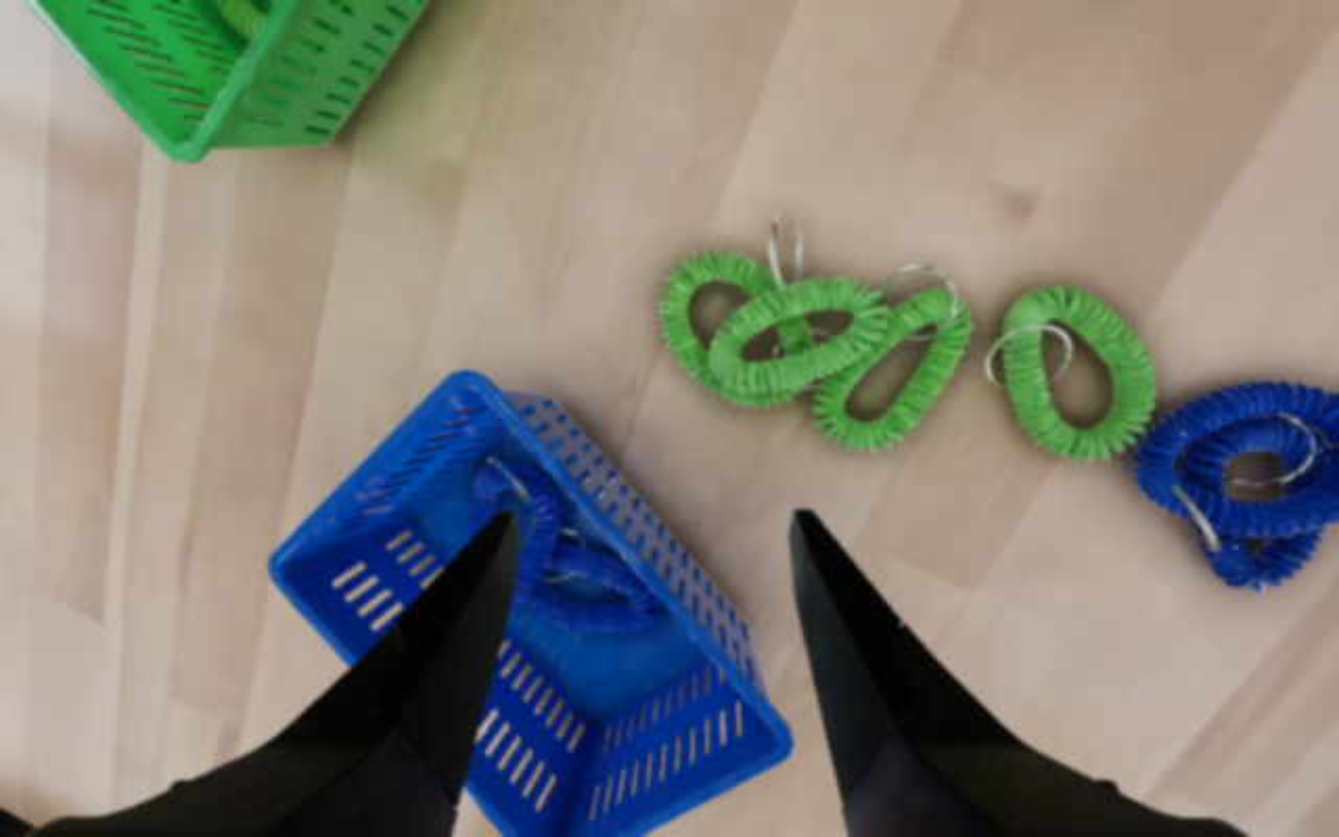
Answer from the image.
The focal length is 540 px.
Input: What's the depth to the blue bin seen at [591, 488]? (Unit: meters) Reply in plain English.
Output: The camera is separated from the blue bin seen at [591, 488] by 0.175 m.
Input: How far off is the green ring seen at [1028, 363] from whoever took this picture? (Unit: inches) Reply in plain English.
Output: In camera coordinates, the green ring seen at [1028, 363] has a depth of 6.7 in.
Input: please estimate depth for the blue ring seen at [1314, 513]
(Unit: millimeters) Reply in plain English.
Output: Measured from the camera, the blue ring seen at [1314, 513] is 156 mm away.
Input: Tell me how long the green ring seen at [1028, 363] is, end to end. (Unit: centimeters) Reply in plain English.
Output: Along its longest axis, the green ring seen at [1028, 363] measures 5.6 cm.
